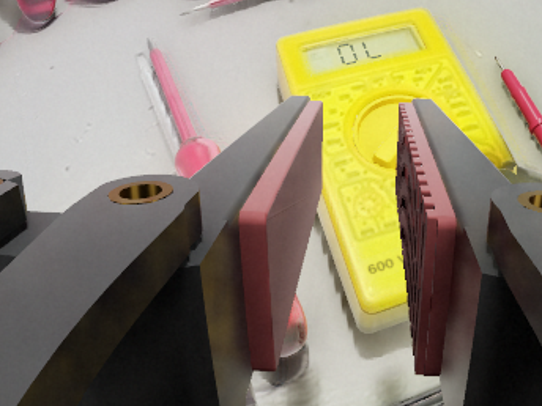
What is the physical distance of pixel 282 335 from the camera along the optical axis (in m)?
0.071

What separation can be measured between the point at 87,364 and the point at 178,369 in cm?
2.0

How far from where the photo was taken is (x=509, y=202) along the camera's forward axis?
4.3cm

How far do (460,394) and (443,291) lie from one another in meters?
0.013

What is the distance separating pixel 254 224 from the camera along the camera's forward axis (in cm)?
5.9

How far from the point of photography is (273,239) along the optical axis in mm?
63

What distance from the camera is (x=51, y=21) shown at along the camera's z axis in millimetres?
292

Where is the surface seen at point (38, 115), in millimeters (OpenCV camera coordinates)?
(-117, -42, 256)

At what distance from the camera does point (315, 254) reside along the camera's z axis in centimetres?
20.1

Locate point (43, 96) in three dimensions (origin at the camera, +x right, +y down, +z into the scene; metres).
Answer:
(-0.117, -0.052, 0.262)

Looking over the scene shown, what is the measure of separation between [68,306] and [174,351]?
1.9 centimetres

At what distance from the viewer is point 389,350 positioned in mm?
180

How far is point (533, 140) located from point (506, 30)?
0.227 ft

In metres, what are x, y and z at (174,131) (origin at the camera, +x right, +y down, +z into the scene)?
(-0.043, -0.031, 0.238)

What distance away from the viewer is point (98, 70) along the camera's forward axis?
0.265m

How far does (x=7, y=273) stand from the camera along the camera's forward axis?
0.035m
